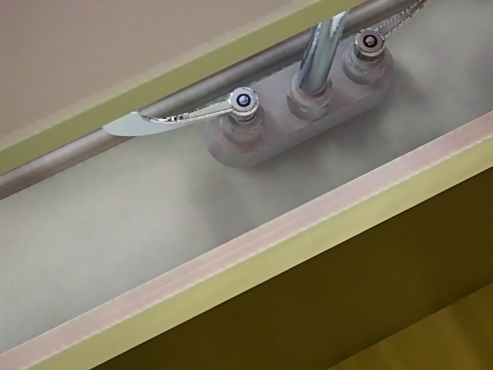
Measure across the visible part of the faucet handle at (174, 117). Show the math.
Real size ≈ 10.8 cm
Edges: (108, 132), (258, 100)
Size in the image = √((258 − 108)² + (132 − 100)²) = 153 px
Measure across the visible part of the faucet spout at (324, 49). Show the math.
Real size ≈ 2.0 cm
Edges: (306, 44), (335, 53)
Size in the image = √((335 − 306)² + (53 − 44)²) = 30 px
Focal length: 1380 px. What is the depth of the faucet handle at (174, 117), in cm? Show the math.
Depth = focal length × real size ÷ size in the image = 1380 × 10.8 ÷ 153 = 97.4 cm
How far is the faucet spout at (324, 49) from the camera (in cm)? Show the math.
Depth = focal length × real size ÷ size in the image = 1380 × 2.0 ÷ 30 = 92.0 cm
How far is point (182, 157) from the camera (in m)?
1.009
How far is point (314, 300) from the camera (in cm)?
119.8
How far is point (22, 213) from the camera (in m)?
0.989
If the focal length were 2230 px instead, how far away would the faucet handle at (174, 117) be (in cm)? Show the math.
Depth = focal length × real size ÷ size in the image = 2230 × 10.8 ÷ 153 = 157.4 cm
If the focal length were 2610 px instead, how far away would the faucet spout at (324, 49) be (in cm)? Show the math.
Depth = focal length × real size ÷ size in the image = 2610 × 2.0 ÷ 30 = 174.0 cm
